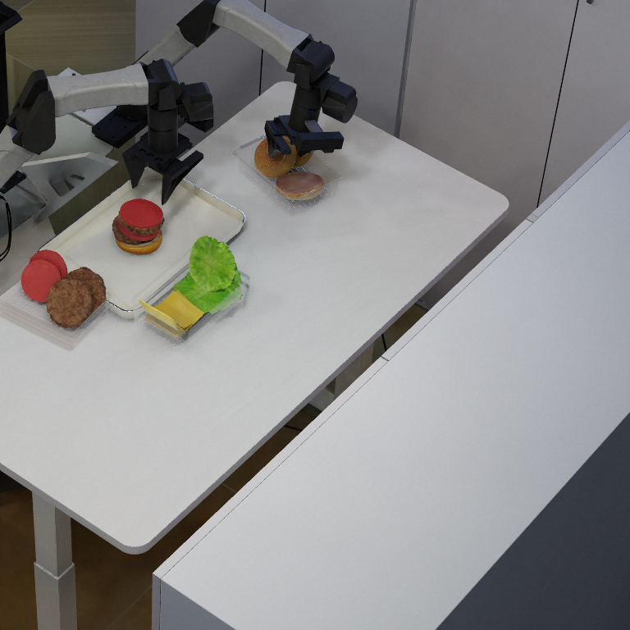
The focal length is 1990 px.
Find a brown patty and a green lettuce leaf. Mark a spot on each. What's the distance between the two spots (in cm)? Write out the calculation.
Brown patty: pixel (77, 305), depth ≈ 372.4 cm
Green lettuce leaf: pixel (211, 264), depth ≈ 378.8 cm
Gap in the image plane ≈ 25.9 cm
Depth gap = 378.8 - 372.4 = 6.4 cm
Straight-line distance = √(gap in the image plane² + depth gap²) = √(25.9² + 6.4²) = 26.7 cm
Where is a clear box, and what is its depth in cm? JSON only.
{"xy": [37, 324], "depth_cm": 369.4}
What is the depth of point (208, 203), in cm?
400.0
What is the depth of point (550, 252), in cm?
336.0
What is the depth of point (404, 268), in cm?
391.9
